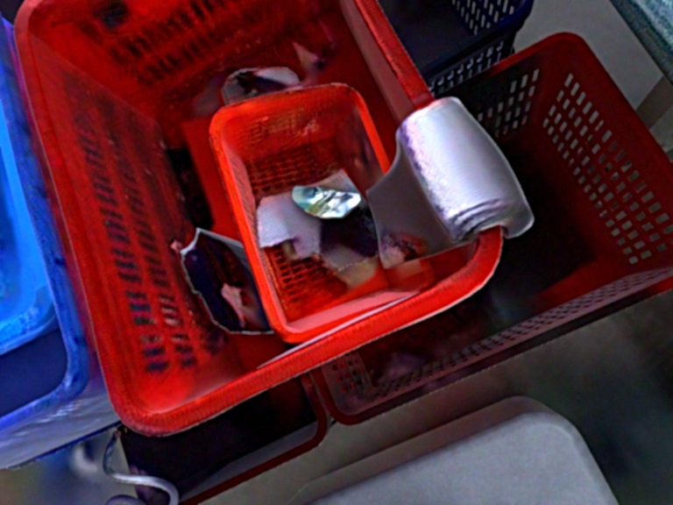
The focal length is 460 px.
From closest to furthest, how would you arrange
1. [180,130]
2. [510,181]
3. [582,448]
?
1. [510,181]
2. [582,448]
3. [180,130]

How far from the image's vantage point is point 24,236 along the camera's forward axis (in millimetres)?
604

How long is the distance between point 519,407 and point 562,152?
519 mm

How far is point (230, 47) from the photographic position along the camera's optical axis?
818 millimetres

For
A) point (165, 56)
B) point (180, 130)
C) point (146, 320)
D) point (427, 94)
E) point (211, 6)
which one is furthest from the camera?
point (180, 130)

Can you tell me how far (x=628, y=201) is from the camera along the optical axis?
0.783 m

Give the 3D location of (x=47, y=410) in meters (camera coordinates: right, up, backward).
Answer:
(-0.313, -0.172, -0.499)

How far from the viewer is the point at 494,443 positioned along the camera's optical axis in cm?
65.4

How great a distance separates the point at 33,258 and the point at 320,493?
546 millimetres

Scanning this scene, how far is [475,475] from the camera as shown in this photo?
0.652 metres

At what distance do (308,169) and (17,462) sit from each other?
2.281 feet

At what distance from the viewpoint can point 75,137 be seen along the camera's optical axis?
60.8cm

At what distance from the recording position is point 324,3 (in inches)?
32.08

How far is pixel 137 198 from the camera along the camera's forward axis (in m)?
0.686

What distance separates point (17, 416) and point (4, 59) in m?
0.460

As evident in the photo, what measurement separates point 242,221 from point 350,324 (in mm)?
211

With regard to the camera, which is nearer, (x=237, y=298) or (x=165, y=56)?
(x=237, y=298)

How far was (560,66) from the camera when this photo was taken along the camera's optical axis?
31.19 inches

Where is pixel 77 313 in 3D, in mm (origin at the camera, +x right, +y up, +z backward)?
(-292, -69, -518)

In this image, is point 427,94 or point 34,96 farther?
point 34,96

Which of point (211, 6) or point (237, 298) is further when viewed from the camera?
point (211, 6)

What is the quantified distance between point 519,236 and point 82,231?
2.593 feet

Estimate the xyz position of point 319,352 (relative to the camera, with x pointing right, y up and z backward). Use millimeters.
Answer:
(-16, -96, -441)
